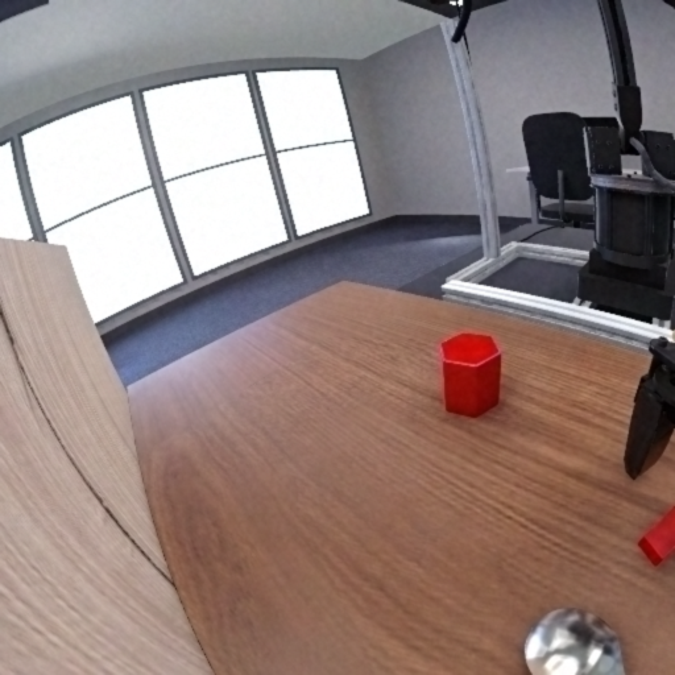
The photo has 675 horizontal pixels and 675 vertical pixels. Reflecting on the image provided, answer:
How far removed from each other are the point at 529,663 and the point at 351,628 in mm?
73

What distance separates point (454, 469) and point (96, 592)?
172mm

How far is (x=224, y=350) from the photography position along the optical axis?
1.231ft

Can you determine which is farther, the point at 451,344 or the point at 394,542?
the point at 451,344

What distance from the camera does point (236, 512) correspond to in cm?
17.1

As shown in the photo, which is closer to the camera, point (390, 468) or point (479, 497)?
point (479, 497)

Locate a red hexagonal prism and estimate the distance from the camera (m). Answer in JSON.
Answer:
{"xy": [472, 357], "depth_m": 0.185}

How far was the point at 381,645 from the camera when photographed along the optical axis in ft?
0.305

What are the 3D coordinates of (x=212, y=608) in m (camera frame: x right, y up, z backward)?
(-0.059, -0.129, -0.116)

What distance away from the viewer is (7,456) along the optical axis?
61 millimetres

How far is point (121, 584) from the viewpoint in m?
0.083

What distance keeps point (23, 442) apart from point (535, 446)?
9.34 inches

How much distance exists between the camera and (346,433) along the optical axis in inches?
8.43

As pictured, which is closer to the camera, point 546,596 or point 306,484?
point 546,596

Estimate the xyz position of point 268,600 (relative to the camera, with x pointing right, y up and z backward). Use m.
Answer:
(-0.032, -0.120, -0.119)

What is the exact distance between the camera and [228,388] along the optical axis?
0.975 ft

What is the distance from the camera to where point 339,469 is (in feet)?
0.613

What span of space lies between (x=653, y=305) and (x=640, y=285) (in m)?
0.024
